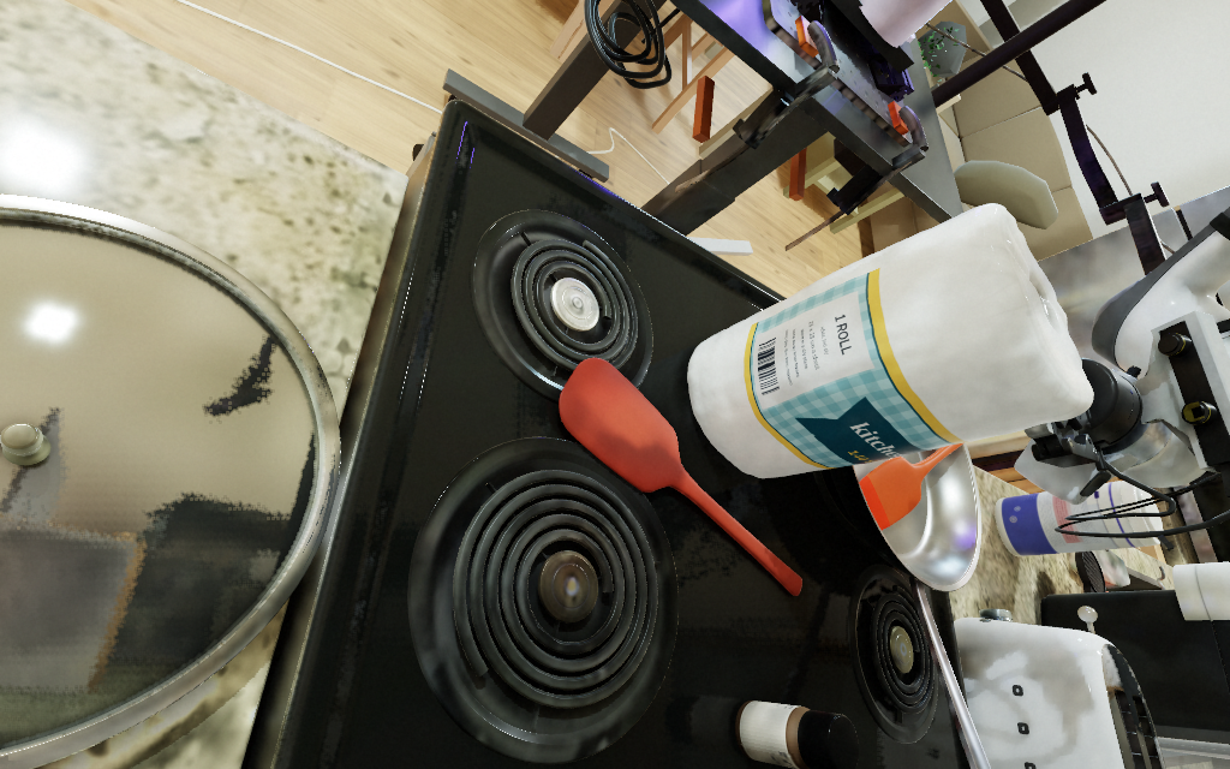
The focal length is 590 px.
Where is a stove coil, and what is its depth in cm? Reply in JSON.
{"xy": [640, 570], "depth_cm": 46.5}
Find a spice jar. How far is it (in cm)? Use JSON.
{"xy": [771, 733], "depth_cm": 46.1}
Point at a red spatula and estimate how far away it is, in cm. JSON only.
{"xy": [603, 413], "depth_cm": 48.8}
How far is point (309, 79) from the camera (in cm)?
144.2
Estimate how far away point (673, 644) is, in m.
0.473
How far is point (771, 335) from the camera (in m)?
0.501
